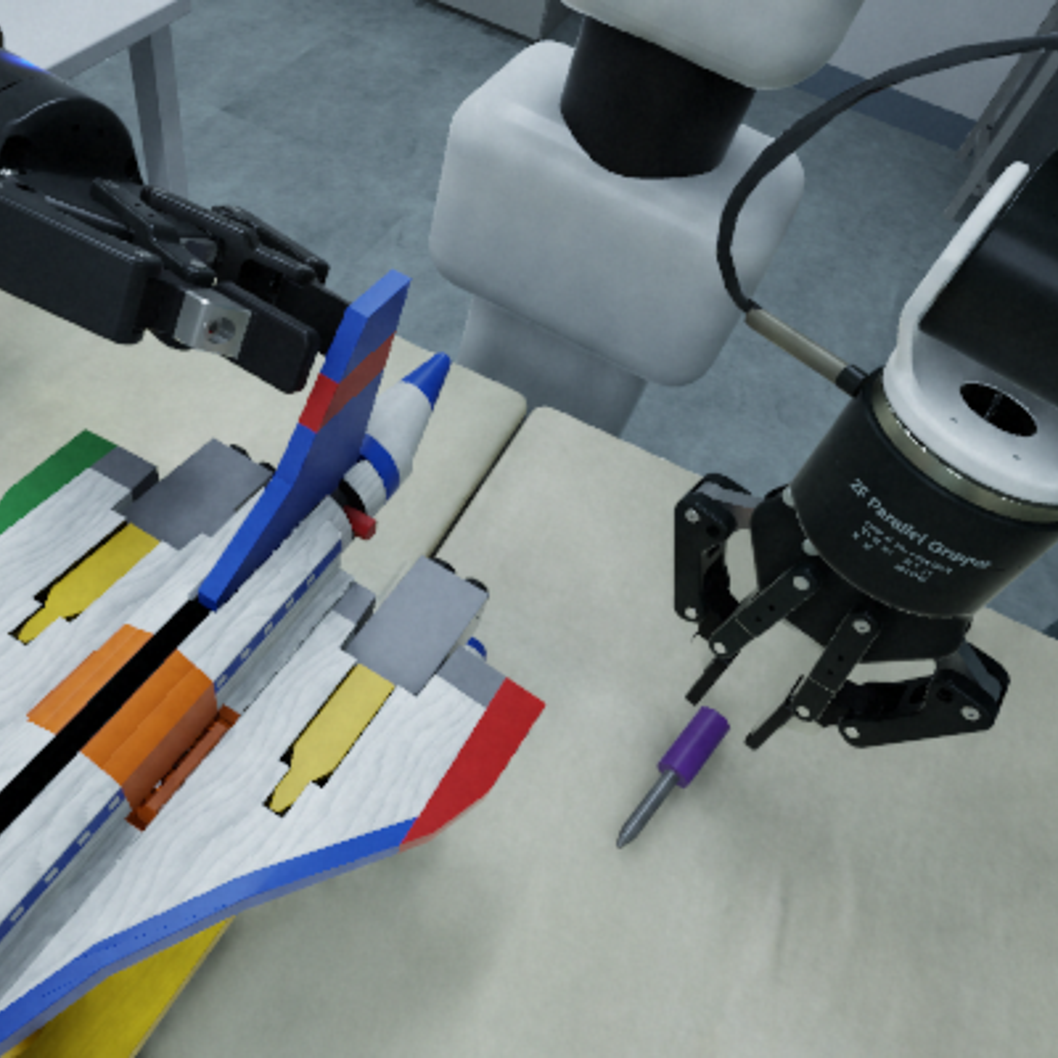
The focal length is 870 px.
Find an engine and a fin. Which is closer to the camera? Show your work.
Engine: pixel (183, 511), depth: about 35.2 cm
Fin: pixel (376, 310), depth: about 28.1 cm
Comparison: 28.1 < 35.2
Closer: fin
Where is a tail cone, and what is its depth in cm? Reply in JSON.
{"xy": [398, 450], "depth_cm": 34.3}
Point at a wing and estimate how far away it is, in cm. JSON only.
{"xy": [411, 739], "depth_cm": 30.4}
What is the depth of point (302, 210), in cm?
209.8
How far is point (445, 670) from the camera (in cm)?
32.2
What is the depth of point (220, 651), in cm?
28.0
